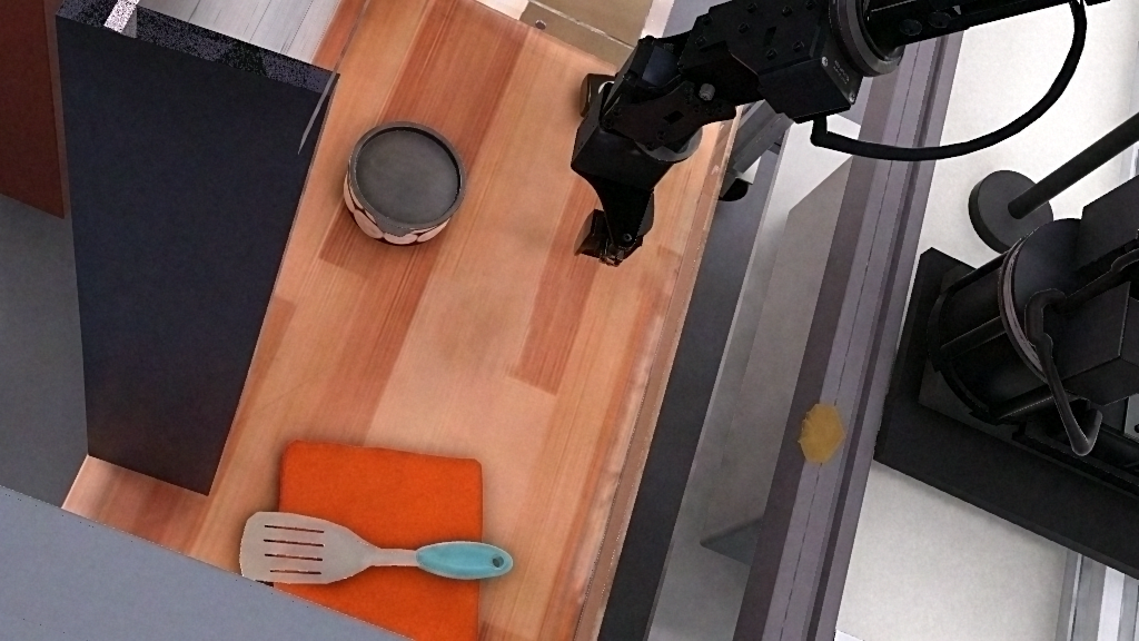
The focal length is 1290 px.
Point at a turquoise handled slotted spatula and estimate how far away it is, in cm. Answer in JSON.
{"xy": [350, 558], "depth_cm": 65.5}
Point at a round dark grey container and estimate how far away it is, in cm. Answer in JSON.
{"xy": [406, 161], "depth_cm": 72.5}
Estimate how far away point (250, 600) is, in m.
0.411
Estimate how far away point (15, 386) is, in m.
1.152
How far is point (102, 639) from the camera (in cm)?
39.4
